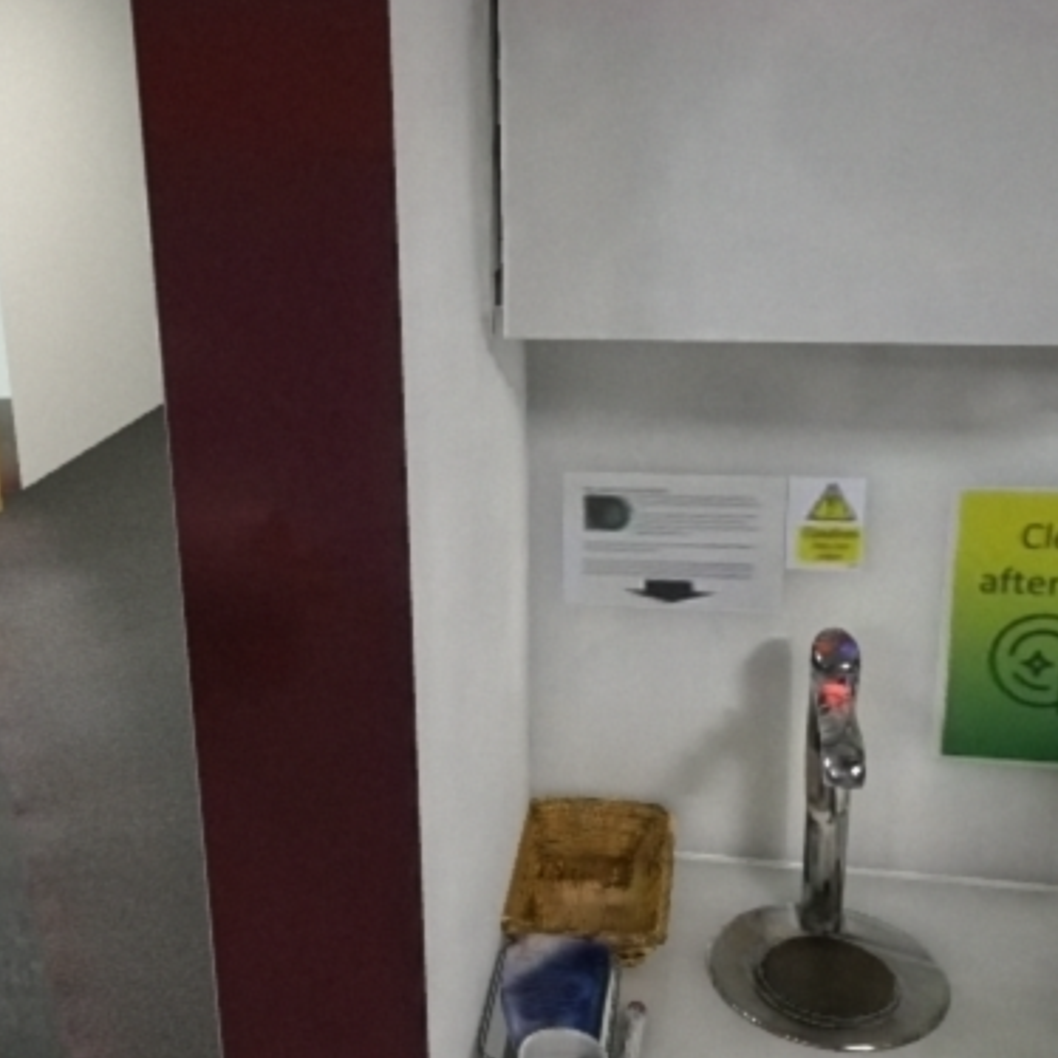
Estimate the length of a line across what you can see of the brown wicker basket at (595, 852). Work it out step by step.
Physical size: about 16.6 cm
Edges: (517, 855), (669, 892)
Size in the image = sqrt((669 - 517)^2 + (892 - 855)^2) = 156 px
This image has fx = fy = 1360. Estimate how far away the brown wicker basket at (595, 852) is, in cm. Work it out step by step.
Depth = focal length * physical size / size in the image = 1360 * 16.6 / 156 = 144.7 cm
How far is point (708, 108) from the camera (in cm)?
100.6
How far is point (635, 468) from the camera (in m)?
1.401
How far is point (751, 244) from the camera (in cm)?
102.3
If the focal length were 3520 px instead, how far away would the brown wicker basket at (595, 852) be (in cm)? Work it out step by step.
Depth = focal length * physical size / size in the image = 3520 * 16.6 / 156 = 374.6 cm
